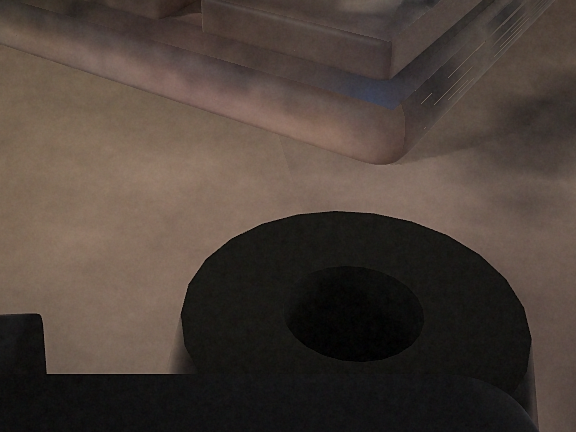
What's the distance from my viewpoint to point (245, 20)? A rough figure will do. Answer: It's roughly 0.23 m from the lens.
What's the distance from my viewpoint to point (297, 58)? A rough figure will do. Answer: It's roughly 0.23 m from the lens.
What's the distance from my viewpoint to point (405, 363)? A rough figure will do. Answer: It's roughly 0.10 m from the lens.
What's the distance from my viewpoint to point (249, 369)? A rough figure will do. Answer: It's roughly 0.09 m from the lens.
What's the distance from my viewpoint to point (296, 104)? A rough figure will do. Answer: It's roughly 0.22 m from the lens.
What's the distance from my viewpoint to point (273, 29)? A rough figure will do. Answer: It's roughly 0.23 m from the lens.
